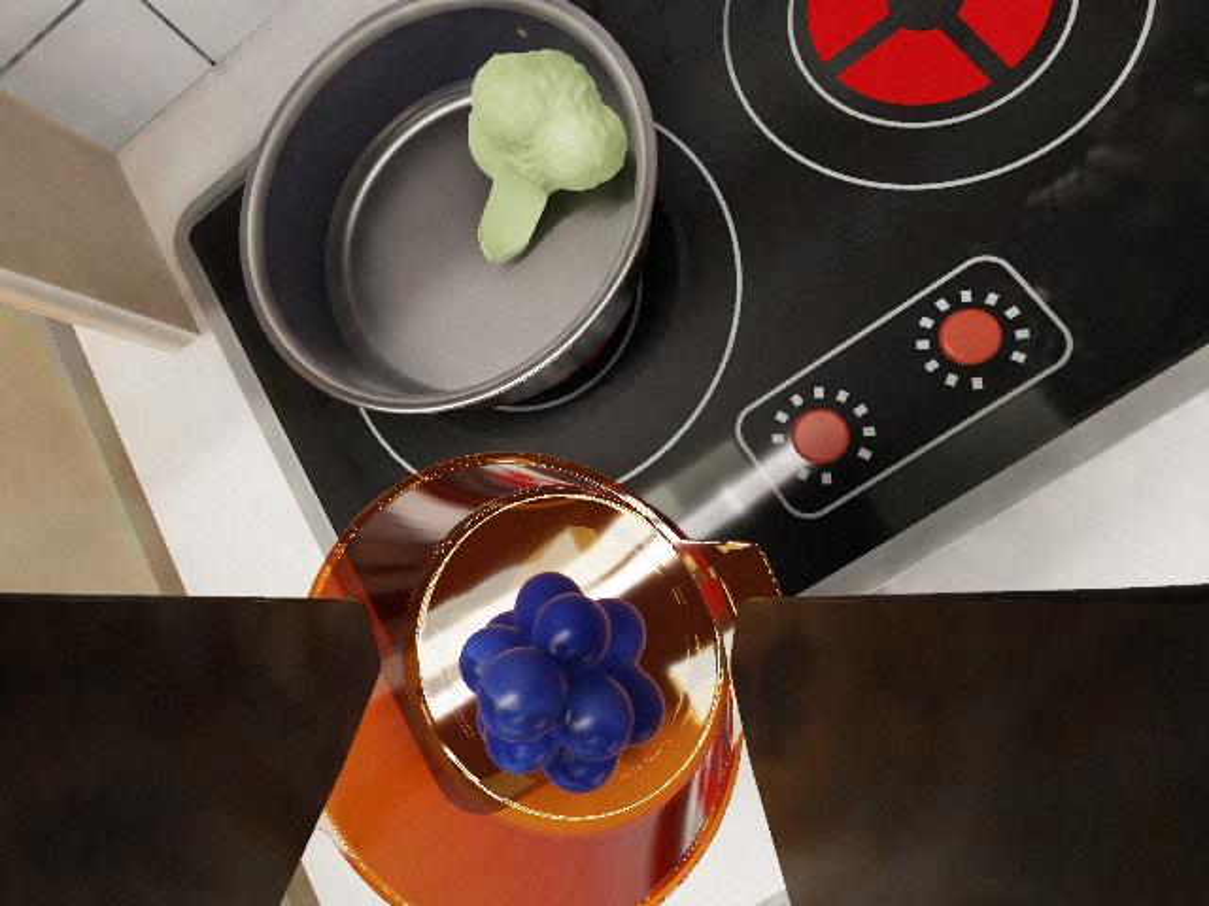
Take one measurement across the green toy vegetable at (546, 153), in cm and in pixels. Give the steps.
Real size ≈ 3.5 cm
Opposite edges: (476, 161), (626, 145)
Size in the image = √((626 - 476)² + (161 - 145)²) = 151 px
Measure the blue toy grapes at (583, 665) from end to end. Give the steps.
Real size ≈ 4.0 cm
Opposite edges: (489, 756), (638, 612)
Size in the image = √((638 - 489)² + (756 - 612)²) = 207 px
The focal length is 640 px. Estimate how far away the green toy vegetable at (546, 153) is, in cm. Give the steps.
Depth = focal length · real size / size in the image = 640 · 3.5 / 151 = 14.8 cm
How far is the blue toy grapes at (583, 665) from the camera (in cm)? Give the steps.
Depth = focal length · real size / size in the image = 640 · 4.0 / 207 = 12.4 cm
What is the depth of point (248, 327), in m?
0.182
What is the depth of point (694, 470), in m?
0.148
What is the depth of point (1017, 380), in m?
0.134
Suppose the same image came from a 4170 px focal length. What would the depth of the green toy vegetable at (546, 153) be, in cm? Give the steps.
Depth = focal length · real size / size in the image = 4170 · 3.5 / 151 = 96.7 cm
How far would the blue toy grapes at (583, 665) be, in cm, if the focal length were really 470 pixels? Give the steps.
Depth = focal length · real size / size in the image = 470 · 4.0 / 207 = 9.1 cm
